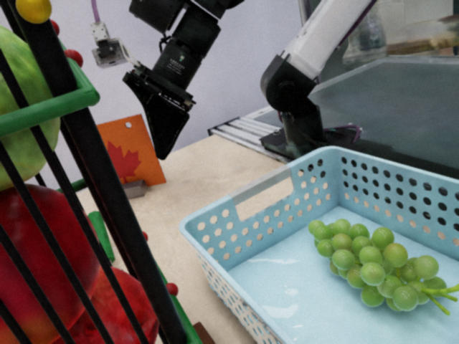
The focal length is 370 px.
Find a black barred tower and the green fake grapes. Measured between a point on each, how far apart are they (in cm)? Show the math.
Black barred tower: pixel (89, 149), depth ≈ 12.6 cm
Green fake grapes: pixel (364, 269), depth ≈ 28.9 cm
Gap in the image plane ≈ 17.5 cm
Depth gap = 28.9 - 12.6 = 16.3 cm
Distance = sqrt(gap in the image plane^2 + depth gap^2) = sqrt(17.5^2 + 16.3^2) = 23.9 cm
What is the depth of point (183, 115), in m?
0.532
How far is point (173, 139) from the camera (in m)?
0.537
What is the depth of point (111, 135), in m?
0.624
